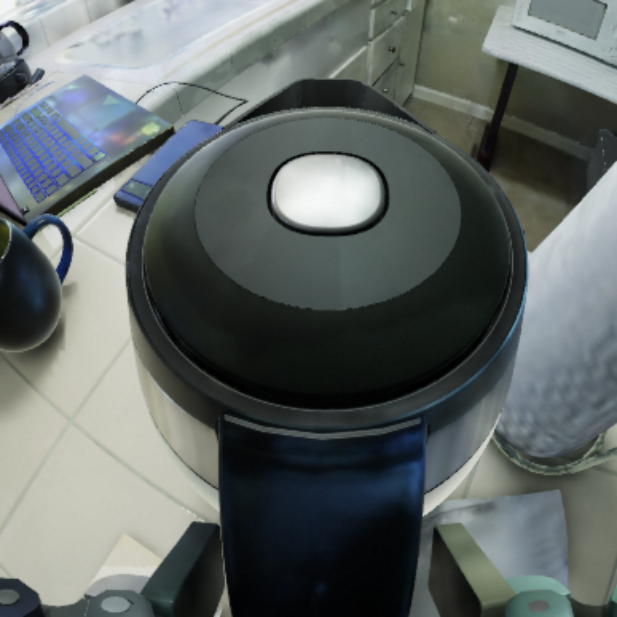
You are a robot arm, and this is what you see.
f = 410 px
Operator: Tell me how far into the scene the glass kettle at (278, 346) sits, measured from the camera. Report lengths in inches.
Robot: 3.0 inches
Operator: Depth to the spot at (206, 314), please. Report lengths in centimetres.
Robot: 8.0 centimetres
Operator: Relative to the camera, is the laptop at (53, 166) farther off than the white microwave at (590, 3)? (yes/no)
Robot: no
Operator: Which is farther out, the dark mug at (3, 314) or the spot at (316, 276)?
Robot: the dark mug at (3, 314)
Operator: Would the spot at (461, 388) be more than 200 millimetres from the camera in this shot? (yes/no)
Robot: no
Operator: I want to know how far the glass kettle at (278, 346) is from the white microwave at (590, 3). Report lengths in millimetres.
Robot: 1794 millimetres
